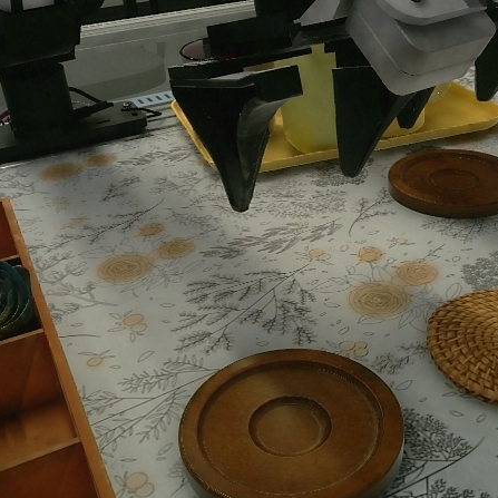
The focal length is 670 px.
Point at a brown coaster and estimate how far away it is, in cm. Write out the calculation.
Location: (261, 423)
Endpoints: (178, 440), (404, 440)
Span in pixels = 404 - 178 = 226 px
True span ≈ 10.7 cm
Distance = focal length * true span / span in pixels = 670 * 10.7 / 226 = 31.7 cm
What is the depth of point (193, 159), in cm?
64.3
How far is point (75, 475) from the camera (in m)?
0.282
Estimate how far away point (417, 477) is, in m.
0.312
